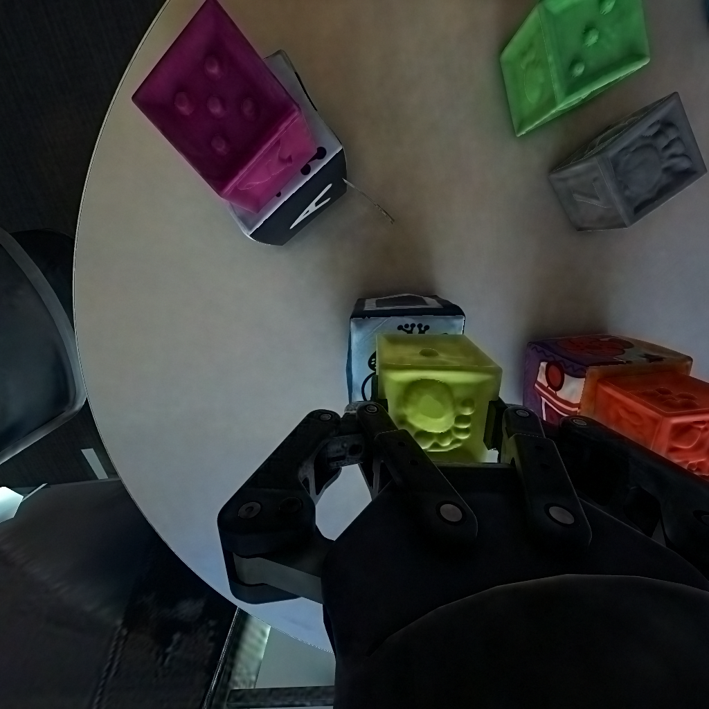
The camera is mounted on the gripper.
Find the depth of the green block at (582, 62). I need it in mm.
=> Approximately 181 mm.
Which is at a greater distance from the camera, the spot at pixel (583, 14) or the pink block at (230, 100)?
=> The spot at pixel (583, 14).
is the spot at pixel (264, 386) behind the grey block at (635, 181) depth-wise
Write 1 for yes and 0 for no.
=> 1
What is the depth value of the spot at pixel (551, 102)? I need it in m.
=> Approximately 0.197 m.
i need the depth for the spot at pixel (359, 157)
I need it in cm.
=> Approximately 25.1 cm.
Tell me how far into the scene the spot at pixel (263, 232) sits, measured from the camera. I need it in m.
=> Approximately 0.204 m.
